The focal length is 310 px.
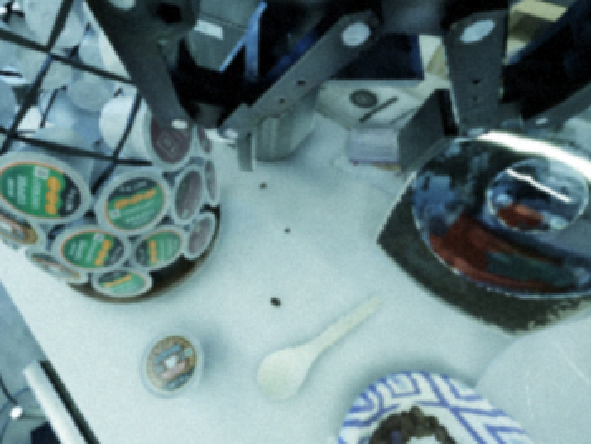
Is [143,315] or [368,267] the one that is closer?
[143,315]

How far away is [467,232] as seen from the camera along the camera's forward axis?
228 millimetres

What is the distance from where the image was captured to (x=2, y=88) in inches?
7.70

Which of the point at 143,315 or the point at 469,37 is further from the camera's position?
the point at 143,315

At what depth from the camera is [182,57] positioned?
0.104 metres

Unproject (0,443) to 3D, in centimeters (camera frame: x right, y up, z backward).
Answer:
(-91.7, -69.0, -83.2)

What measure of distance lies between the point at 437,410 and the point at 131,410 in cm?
25.8

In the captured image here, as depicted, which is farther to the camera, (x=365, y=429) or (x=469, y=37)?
(x=365, y=429)

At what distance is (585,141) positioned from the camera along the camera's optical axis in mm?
199

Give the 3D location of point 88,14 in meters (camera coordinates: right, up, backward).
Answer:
(-0.147, 0.148, -0.197)

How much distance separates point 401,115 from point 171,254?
406mm

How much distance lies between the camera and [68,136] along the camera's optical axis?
16.5 centimetres

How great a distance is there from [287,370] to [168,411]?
0.359 ft

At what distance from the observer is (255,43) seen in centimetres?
9.4

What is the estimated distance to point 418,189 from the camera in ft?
0.791

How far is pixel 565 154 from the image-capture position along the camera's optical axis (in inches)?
8.00

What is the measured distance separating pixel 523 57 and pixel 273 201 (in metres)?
0.289

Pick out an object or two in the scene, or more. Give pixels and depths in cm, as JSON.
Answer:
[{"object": "striped dish", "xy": [464, 406], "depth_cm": 26.3}, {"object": "coffee pod", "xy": [182, 358], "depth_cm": 23.2}]
